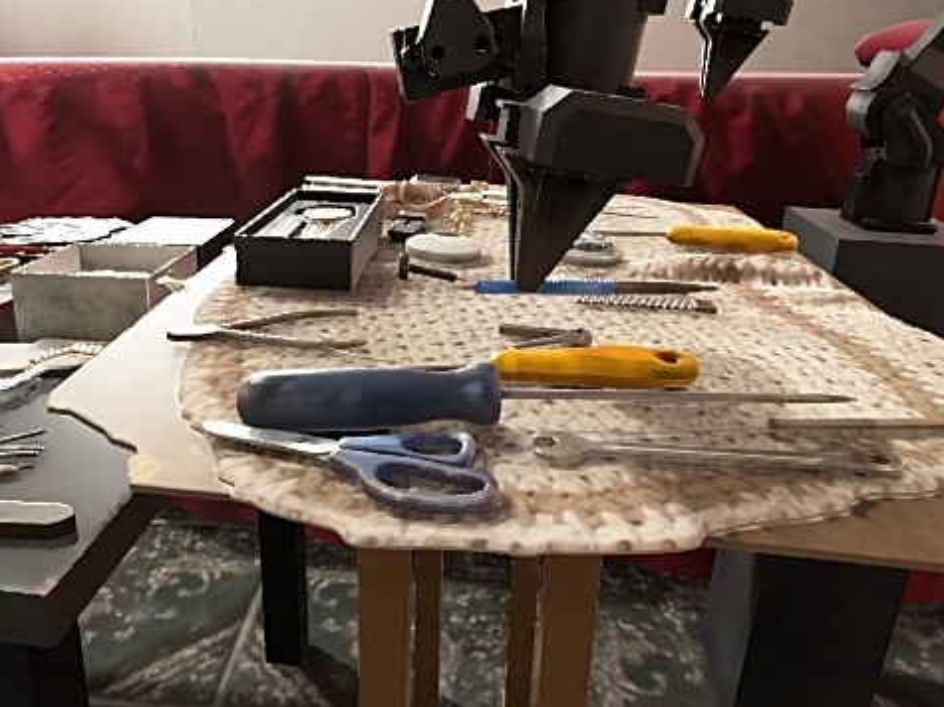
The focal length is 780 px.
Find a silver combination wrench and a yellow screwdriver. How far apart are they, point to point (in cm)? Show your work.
Silver combination wrench: at (573, 447), depth ≈ 31.0 cm
Yellow screwdriver: at (726, 241), depth ≈ 62.7 cm
Difference across the image ≈ 22.2 cm
Depth difference = 62.7 − 31.0 = 31.7 cm
Straight-line distance = √(difference across the image² + depth difference²) = √(22.2² + 31.7²) = 38.7 cm
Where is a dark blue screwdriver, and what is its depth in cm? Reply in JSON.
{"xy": [346, 402], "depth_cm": 31.1}
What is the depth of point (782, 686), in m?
0.856
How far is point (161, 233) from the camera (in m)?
0.653
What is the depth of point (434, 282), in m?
0.524
